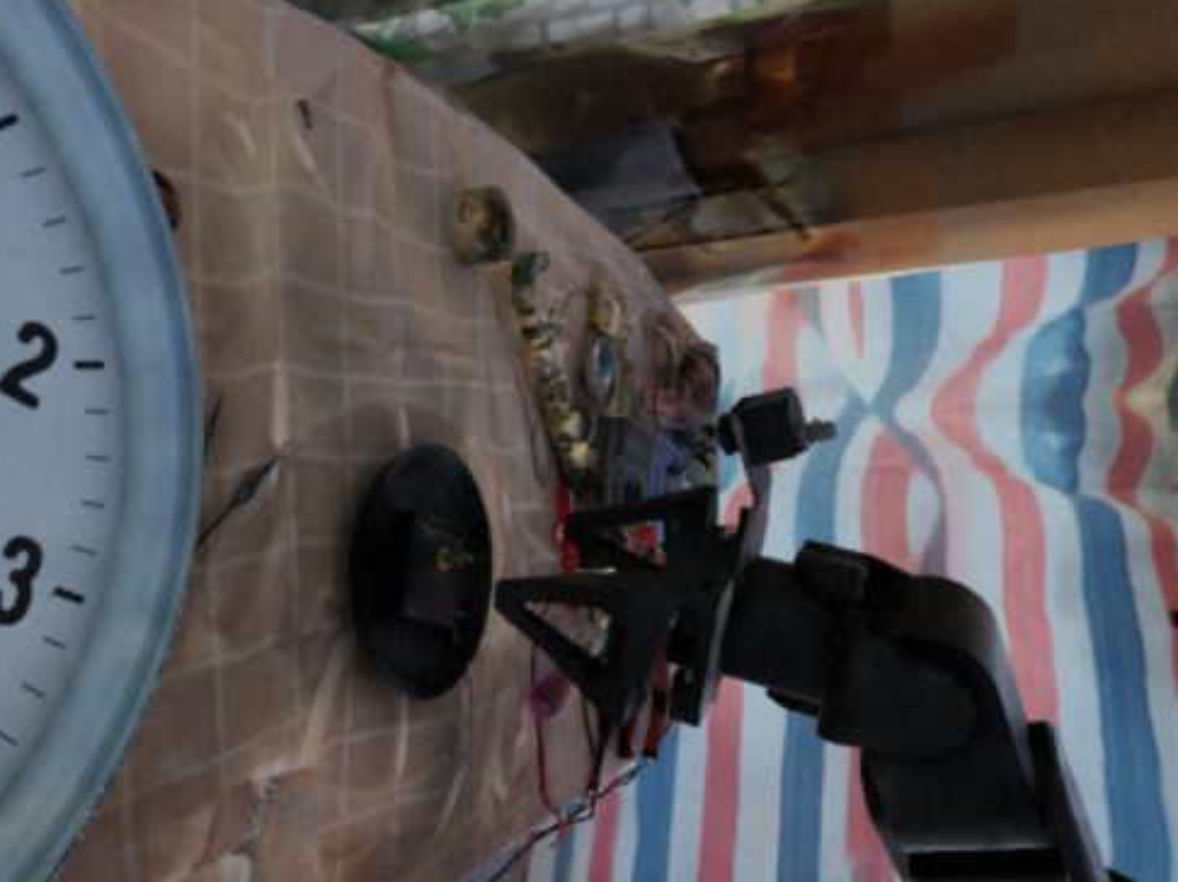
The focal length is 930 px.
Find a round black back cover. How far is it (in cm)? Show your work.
Pixel: (386, 548)
Opposite edges: (419, 444), (419, 700)
Apparent span = 700 - 444 = 256 px
Real span ≈ 13.0 cm
Distance from the camera = focal length × real span / apparent span = 930 × 13.0 / 256 = 47.2 cm
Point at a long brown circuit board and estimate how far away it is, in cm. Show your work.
Pixel: (536, 362)
Opposite edges: (516, 254), (586, 463)
Apparent span = √((586 - 516)² + (463 - 254)²) = 220 px
Real span ≈ 15.1 cm
Distance from the camera = focal length × real span / apparent span = 930 × 15.1 / 220 = 63.8 cm
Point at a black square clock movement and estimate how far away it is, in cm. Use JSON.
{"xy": [427, 602], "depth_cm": 46.6}
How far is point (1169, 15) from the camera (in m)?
0.730
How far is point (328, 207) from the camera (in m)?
0.420
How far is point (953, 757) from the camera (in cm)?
37.4
